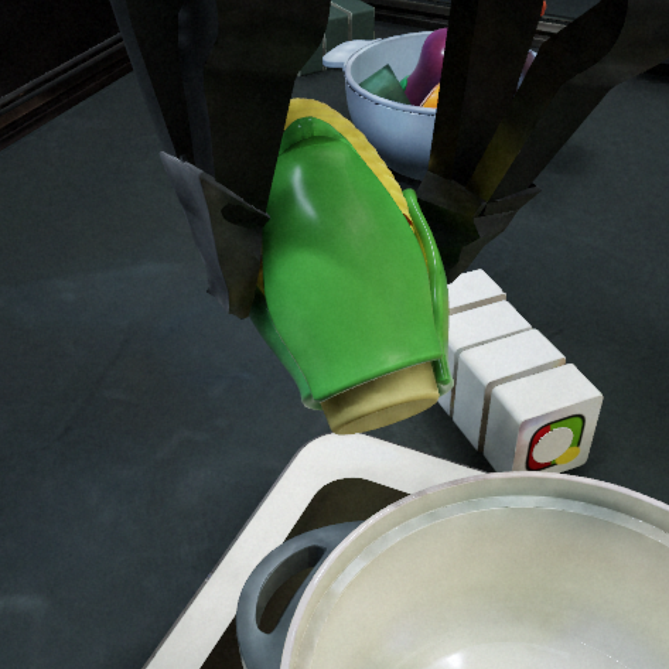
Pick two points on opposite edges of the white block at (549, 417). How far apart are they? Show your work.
True size: about 4.2 cm
Endpoints: (488, 416), (598, 419)
Apparent size = sqrt((598 - 488)^2 + (419 - 416)^2) = 110 px
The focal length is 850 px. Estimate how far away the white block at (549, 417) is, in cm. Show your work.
Depth = focal length * true size / apparent size = 850 * 4.2 / 110 = 32.5 cm
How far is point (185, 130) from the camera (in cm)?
15.8
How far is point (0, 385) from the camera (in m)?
0.377
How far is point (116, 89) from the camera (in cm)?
60.7
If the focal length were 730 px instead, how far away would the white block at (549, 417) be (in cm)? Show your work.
Depth = focal length * true size / apparent size = 730 * 4.2 / 110 = 27.9 cm
